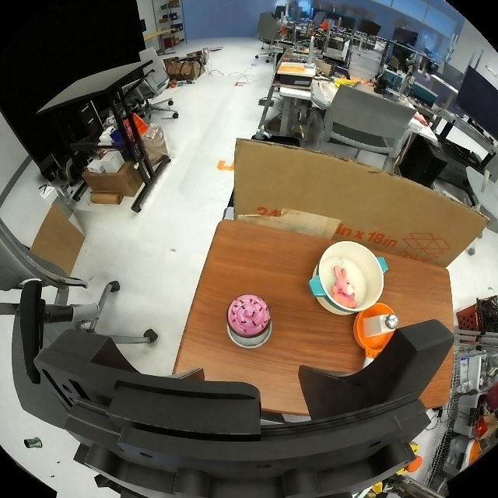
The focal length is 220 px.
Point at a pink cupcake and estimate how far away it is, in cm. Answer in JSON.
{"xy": [254, 319], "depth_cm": 21.0}
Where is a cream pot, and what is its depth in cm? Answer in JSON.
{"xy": [358, 271], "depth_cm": 39.8}
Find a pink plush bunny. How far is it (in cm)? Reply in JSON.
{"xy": [343, 290], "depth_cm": 35.1}
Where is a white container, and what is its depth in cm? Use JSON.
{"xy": [382, 323], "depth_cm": 29.3}
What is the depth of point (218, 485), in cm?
2.4
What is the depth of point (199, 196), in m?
1.439
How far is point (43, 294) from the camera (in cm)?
108.1
